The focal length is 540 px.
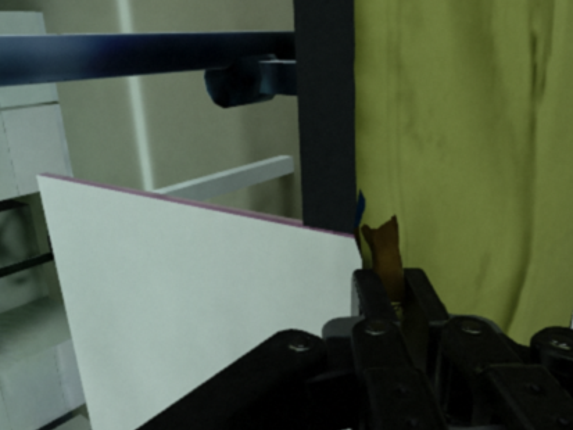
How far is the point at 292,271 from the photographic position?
2.477ft

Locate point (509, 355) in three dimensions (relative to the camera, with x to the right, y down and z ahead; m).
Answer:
(0.046, 0.029, 0.112)

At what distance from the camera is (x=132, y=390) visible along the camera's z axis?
118.9 centimetres

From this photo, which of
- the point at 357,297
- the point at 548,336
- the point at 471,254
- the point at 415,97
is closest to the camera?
the point at 548,336

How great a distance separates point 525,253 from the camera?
25.0 cm

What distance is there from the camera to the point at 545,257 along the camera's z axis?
271 mm

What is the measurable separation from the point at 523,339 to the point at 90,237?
1.006m

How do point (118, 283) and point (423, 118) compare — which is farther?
point (118, 283)

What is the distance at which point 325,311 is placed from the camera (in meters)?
0.733

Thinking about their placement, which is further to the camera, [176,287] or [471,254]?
[176,287]

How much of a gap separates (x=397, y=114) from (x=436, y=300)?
0.060 meters

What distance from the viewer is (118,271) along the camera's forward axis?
108.7cm

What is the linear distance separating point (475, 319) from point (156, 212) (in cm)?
86.0

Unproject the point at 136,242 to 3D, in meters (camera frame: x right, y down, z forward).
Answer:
(-0.285, 0.052, 1.010)

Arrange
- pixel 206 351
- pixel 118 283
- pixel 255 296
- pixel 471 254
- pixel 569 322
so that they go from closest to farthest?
1. pixel 471 254
2. pixel 569 322
3. pixel 255 296
4. pixel 206 351
5. pixel 118 283

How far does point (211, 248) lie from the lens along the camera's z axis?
86.3cm

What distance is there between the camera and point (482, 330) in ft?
0.402

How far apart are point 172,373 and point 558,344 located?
1.018 metres

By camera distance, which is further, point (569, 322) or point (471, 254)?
point (569, 322)

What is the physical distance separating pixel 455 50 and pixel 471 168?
45 mm

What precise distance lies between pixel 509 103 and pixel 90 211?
39.85 inches

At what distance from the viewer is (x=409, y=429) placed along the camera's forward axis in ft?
0.278

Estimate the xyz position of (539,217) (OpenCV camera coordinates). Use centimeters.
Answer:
(11.9, 0.1, 25.5)
